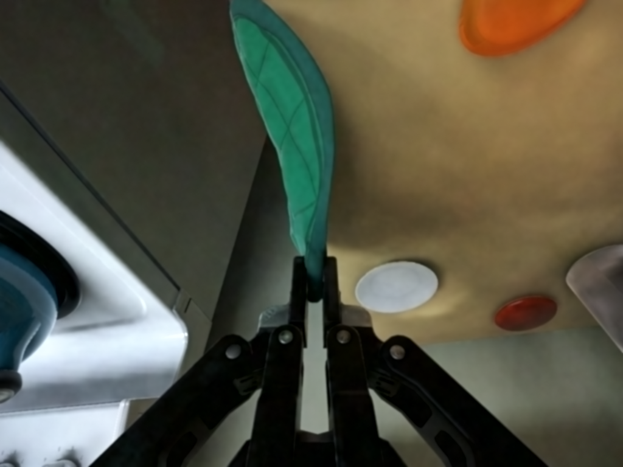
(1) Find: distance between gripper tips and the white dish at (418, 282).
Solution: My estimate: 24.2 cm.
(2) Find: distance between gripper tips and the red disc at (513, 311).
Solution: My estimate: 35.6 cm.
